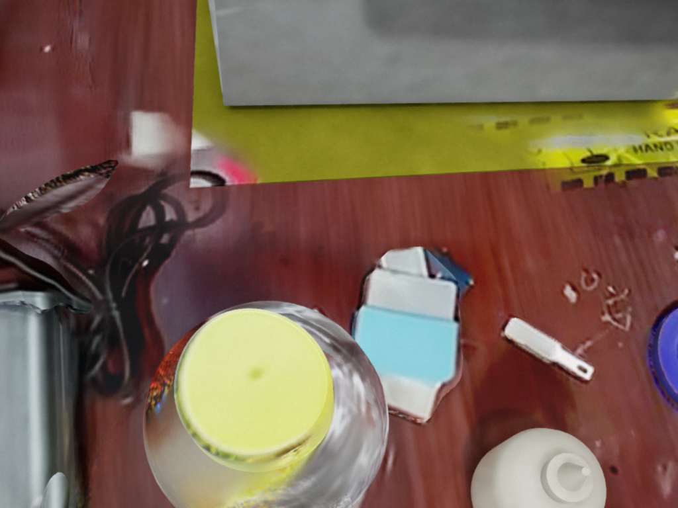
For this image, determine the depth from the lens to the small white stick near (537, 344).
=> 307 millimeters
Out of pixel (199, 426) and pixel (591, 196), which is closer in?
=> pixel (199, 426)
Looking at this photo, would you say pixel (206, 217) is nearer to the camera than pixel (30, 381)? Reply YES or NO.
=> NO
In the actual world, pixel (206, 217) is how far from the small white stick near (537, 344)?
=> 150 millimeters
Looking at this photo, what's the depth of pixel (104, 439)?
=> 279 millimeters
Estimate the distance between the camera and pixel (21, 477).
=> 244 millimeters
